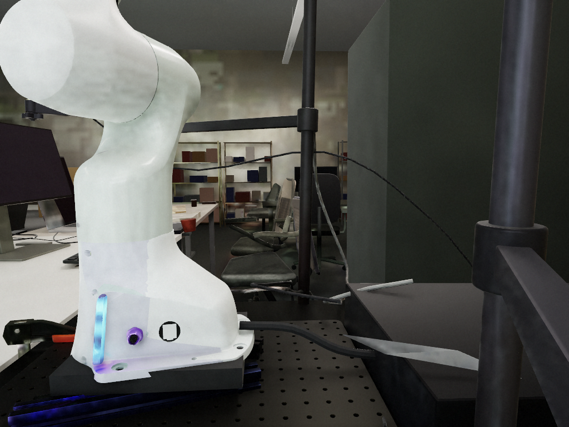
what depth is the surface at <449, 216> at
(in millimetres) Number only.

1327

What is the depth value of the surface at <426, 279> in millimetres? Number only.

1346

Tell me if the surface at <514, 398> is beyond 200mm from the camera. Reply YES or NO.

YES

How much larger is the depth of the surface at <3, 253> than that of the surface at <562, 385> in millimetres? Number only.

1269

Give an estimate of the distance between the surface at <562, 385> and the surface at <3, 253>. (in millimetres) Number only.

1674

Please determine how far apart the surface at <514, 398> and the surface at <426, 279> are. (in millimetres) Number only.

1150

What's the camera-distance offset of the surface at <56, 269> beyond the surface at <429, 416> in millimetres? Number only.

833

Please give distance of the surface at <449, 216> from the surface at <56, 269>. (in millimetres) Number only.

1296

